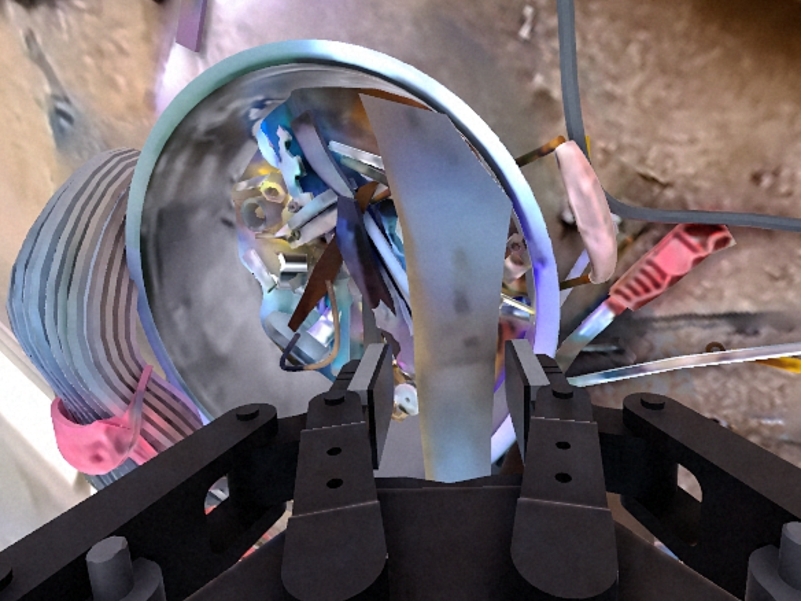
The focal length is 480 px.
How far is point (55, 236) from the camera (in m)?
0.364
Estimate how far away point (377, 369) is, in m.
0.132
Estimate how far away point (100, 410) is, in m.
0.326
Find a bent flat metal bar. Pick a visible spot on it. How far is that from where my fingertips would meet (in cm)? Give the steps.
Where the fingertips would meet: pixel (449, 379), depth ≈ 15.2 cm
Bent flat metal bar: pixel (457, 244), depth ≈ 14.3 cm
Ahead = object depth − fingertip depth = 14.3 − 15.2 = -0.9 cm
Right of the fingertips ≈ 0.2 cm
Down from the fingertips ≈ -4.1 cm
Total distance = √(ahead² + right² + down²) = √((-0.9)² + 0.2² + (-4.1)²) = 4.2 cm
